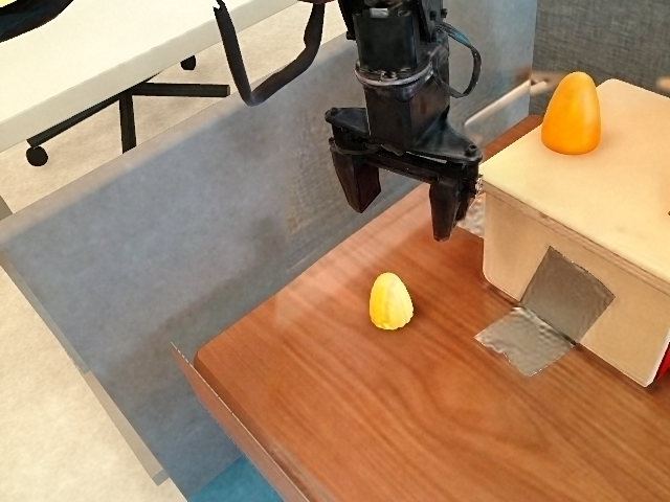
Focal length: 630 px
Tell me how far it is between pixel (x=587, y=69) and pixel (x=497, y=413). Use cm. Digits only.
31.8
Give me the range from the camera to pixel (x=578, y=350). Use cm. Digits only.
40.8
What's the distance to pixel (x=587, y=69) from the camera position? Use cm. Digits only.
53.8
Measure the straight-line distance from pixel (x=397, y=158) to pixel (x=430, y=501). Use cm. Digits only.
19.6
How far off is pixel (x=497, y=413) from whoever took this picture? Use cm. Digits only.
38.6
Guess how far pixel (x=490, y=201) is from the lens. Use cm. Digits only.
40.6
Give the depth of pixel (x=552, y=101) relative to the camera. Use cm. Digits only.
38.7
Please report the distance between the lens and pixel (x=397, y=158). Use cm. Digits only.
36.9
